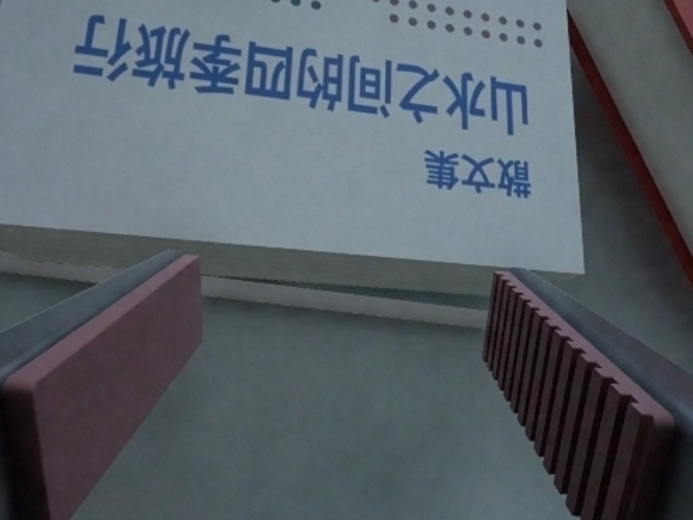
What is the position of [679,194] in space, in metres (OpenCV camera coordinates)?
(0.137, -0.026, 0.211)

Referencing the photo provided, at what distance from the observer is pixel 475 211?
14.8 cm

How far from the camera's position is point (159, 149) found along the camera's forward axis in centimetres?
13.4

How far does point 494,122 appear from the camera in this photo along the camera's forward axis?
156mm

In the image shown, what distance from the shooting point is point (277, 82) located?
0.477 feet

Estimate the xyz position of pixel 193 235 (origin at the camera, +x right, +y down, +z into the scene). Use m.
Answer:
(-0.040, -0.006, 0.130)

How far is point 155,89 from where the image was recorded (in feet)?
0.451

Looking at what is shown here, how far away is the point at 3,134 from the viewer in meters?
0.127

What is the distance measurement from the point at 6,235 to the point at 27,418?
4.03 inches

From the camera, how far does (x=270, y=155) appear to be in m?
0.139

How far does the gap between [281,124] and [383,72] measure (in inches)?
1.41

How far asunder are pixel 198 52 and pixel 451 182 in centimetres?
8.0

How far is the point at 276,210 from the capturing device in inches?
5.35

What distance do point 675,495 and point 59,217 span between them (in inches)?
5.21

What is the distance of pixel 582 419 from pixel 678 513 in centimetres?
1.5

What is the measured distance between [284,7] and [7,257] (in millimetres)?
122

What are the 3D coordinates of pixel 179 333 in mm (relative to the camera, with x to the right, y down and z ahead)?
(-31, 14, 92)

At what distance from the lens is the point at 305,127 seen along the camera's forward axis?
0.144 m
